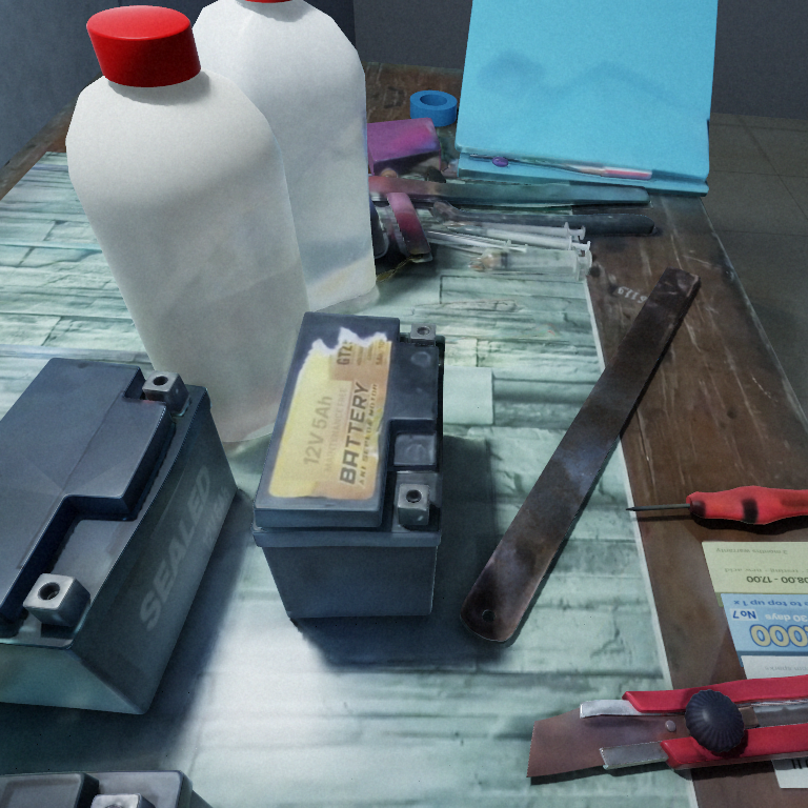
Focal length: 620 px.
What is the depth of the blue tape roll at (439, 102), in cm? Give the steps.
Real size ≈ 4.7 cm
Endpoints: (410, 108), (456, 108)
Size in the image = 456 − 410 = 46 px
Distance from the camera = focal length × real size ÷ size in the image = 620 × 4.7 ÷ 46 = 63.3 cm
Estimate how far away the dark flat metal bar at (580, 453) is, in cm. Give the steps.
Real size ≈ 2.8 cm
Endpoints: (559, 442), (602, 464)
Size in the image = √((602 − 559)² + (464 − 442)²) = 48 px
Distance from the camera = focal length × real size ÷ size in the image = 620 × 2.8 ÷ 48 = 36.2 cm
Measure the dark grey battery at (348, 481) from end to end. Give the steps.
Real size ≈ 13.8 cm
Endpoints: (340, 616), (360, 315)
Size in the image = √((360 − 340)² + (616 − 315)²) = 302 px
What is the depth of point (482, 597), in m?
0.295
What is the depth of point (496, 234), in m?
0.488
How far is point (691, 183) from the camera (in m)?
0.578
